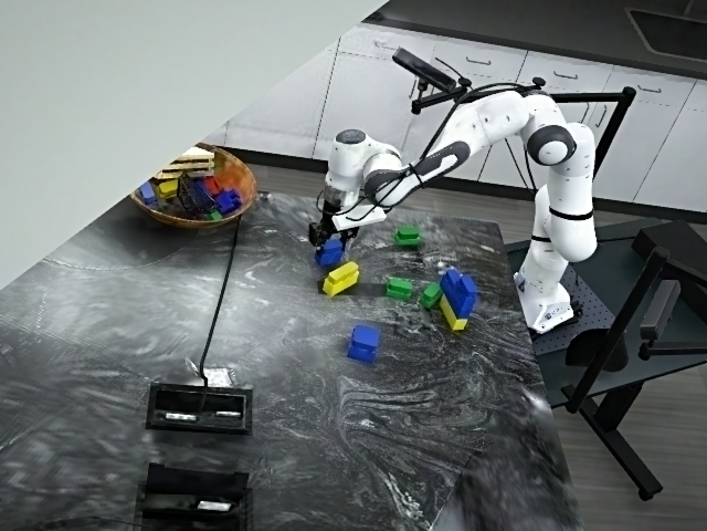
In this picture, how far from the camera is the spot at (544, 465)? approximately 7.0 ft
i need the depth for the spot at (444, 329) approximately 7.8 ft
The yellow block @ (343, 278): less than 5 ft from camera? no
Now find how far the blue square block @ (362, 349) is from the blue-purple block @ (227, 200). approximately 1.9 ft
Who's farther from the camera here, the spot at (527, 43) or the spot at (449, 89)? the spot at (527, 43)
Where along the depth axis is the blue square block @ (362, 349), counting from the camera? approximately 7.2 ft
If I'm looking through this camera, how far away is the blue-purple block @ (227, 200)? approximately 8.1 ft
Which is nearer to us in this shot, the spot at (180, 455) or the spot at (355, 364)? the spot at (180, 455)
